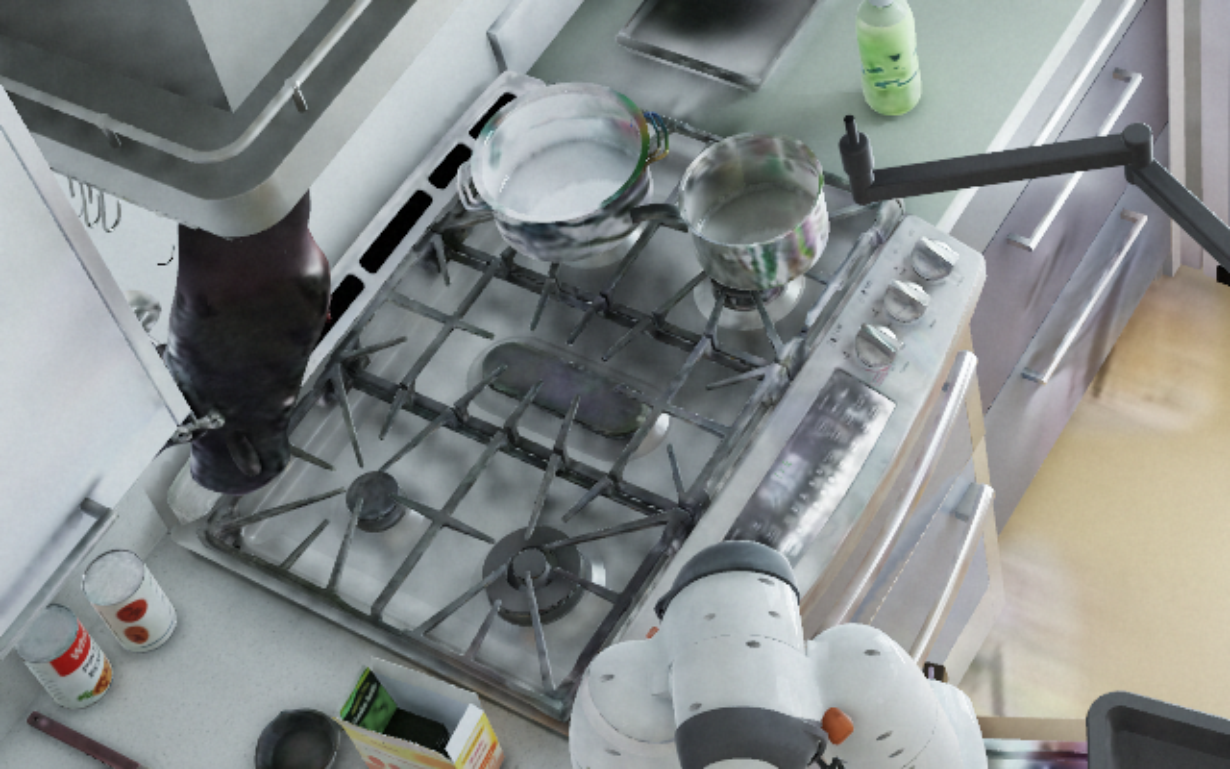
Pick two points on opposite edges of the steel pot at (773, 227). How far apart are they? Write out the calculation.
Actual size ≈ 18.3 cm
Edge pixels: (695, 257), (818, 161)
Apparent size = sqrt((818 - 695)^2 + (257 - 161)^2) = 156 px
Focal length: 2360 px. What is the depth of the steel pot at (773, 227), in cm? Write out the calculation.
Depth = focal length * actual size / apparent size = 2360 * 18.3 / 156 = 276.8 cm
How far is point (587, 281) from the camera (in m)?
2.958
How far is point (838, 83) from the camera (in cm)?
302.6
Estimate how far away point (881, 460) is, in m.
2.696
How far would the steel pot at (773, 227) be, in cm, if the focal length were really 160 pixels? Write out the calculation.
Depth = focal length * actual size / apparent size = 160 * 18.3 / 156 = 18.8 cm
